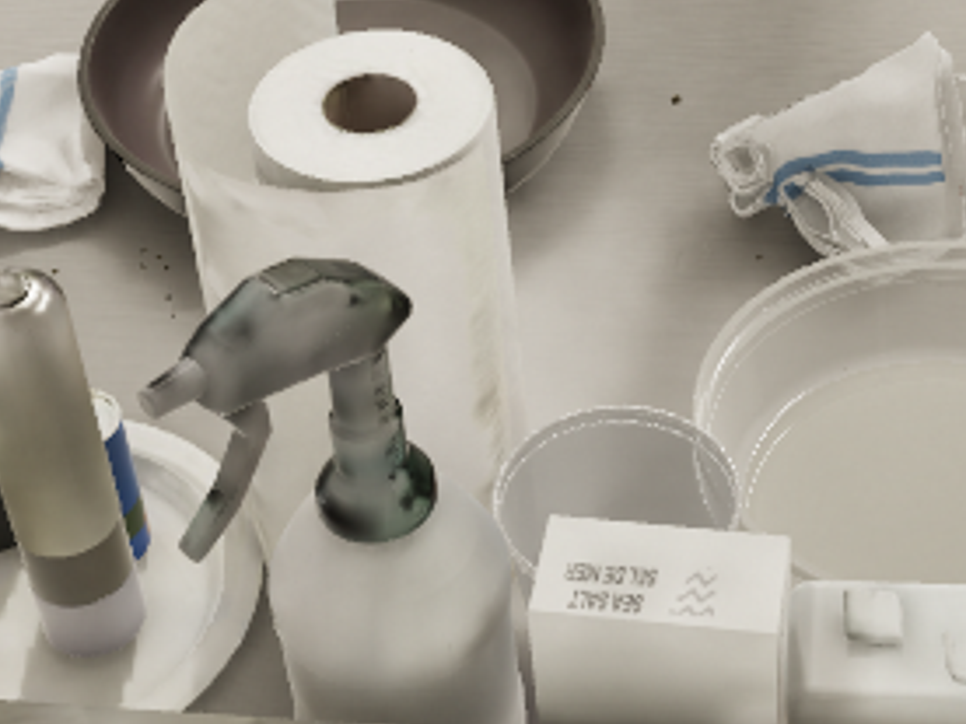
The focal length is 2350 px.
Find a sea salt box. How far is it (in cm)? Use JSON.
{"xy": [708, 662], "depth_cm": 94.0}
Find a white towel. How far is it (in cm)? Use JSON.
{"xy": [40, 141], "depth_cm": 140.0}
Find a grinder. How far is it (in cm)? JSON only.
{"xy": [68, 449], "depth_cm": 104.4}
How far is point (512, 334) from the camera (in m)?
1.077
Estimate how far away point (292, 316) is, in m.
0.872
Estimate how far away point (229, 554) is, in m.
1.161
